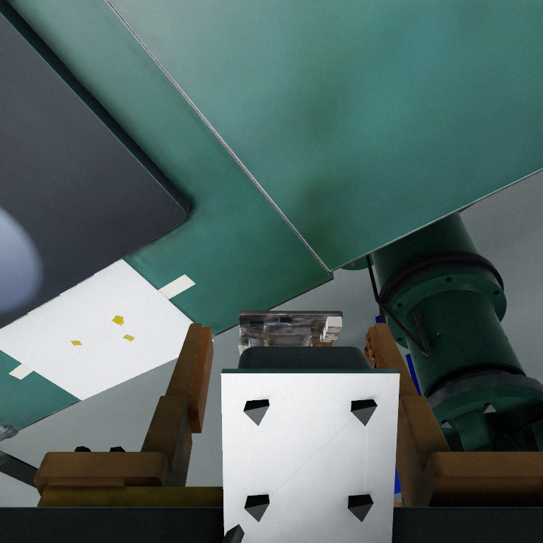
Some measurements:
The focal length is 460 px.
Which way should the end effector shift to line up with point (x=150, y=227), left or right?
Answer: left
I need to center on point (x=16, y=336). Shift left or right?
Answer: left
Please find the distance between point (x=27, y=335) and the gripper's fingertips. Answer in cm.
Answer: about 41.6 centimetres
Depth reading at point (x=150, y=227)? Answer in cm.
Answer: about 37.2 centimetres
